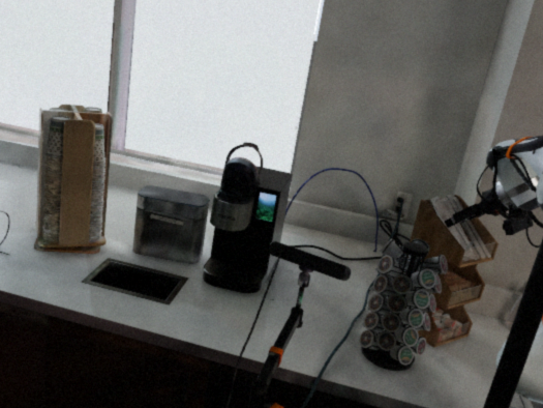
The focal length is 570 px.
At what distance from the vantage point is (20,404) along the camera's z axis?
1.751m

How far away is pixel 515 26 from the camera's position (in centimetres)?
187.2

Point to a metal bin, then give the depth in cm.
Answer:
(157, 240), 195.5 cm

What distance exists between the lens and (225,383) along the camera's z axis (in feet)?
5.149

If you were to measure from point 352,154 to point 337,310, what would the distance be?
29.88 inches

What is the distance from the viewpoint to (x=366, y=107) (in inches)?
90.75

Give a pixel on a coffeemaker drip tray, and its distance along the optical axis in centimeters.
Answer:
(218, 273), 186.2 centimeters

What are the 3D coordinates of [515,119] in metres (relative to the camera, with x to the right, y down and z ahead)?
(0.747, -0.260, 1.813)

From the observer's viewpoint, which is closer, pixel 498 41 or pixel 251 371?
pixel 251 371

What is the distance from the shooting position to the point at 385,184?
7.834 feet

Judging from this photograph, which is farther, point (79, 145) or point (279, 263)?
point (279, 263)

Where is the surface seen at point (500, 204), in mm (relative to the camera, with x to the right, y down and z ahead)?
(610, 0, 1585)

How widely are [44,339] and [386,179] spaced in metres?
1.438

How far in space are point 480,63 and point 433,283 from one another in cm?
105.8

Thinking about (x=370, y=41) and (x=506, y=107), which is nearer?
(x=506, y=107)

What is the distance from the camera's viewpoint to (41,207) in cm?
190.9

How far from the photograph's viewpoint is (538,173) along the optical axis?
1.285 m

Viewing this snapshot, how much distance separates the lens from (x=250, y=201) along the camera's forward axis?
1.812 m

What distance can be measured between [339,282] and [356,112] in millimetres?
705
